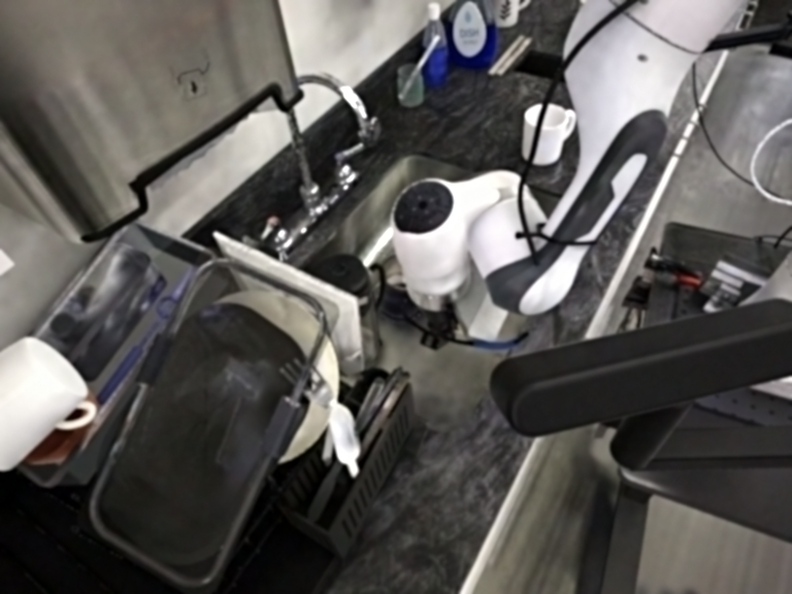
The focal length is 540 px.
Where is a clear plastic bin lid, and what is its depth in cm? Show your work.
Location: (231, 426)
Endpoints: (141, 566), (276, 276)
Span in the image = √((276 − 141)² + (566 − 276)²) = 320 px
Physical span ≈ 32.5 cm
Distance = focal length × physical span / span in the image = 540 × 32.5 / 320 = 54.8 cm
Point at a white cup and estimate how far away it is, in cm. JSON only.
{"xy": [50, 393], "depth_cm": 56.7}
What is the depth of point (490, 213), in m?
0.611
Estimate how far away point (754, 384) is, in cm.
26.5
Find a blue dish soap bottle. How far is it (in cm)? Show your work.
Location: (474, 50)
Endpoints: (447, 34), (496, 34)
Span in the image = 496 − 447 = 49 px
Physical span ≈ 11.5 cm
Distance = focal length × physical span / span in the image = 540 × 11.5 / 49 = 126.7 cm
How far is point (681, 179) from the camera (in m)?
2.197
